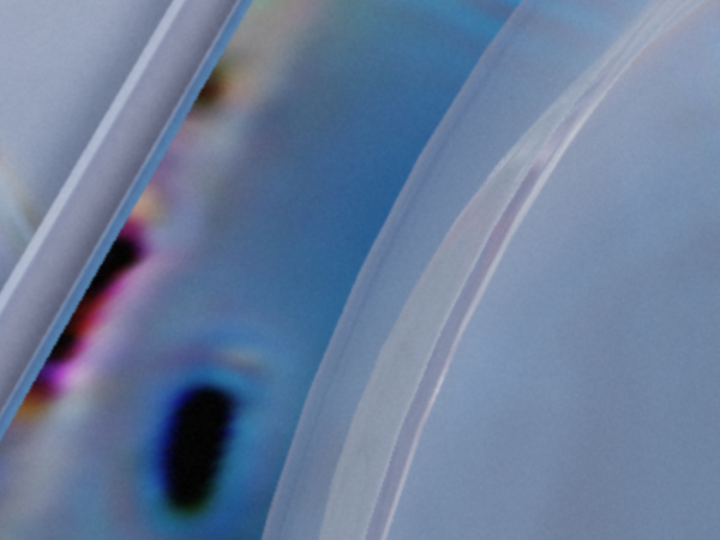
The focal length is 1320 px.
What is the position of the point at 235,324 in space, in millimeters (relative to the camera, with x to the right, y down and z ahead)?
(-14, 6, 149)

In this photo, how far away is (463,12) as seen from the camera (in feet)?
0.516

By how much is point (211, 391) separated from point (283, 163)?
27 millimetres

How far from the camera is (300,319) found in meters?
0.152

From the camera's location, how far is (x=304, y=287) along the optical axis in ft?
0.498

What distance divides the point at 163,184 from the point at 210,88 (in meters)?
0.012

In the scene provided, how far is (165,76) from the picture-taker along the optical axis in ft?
0.507

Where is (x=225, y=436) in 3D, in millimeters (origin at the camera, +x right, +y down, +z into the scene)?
(-15, 19, 149)

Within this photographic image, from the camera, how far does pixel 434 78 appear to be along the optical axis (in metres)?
0.156

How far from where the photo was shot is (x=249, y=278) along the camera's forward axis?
5.90 inches

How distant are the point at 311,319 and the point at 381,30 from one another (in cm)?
3.4

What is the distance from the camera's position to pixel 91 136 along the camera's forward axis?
0.182 meters

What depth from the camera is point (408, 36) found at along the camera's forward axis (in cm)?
15.5

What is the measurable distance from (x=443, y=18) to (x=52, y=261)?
2.11 inches

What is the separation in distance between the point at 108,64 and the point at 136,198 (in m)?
0.043

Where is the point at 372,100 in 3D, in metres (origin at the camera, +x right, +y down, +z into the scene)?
(0.001, -0.020, 0.154)

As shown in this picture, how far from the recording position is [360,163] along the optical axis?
15.4cm
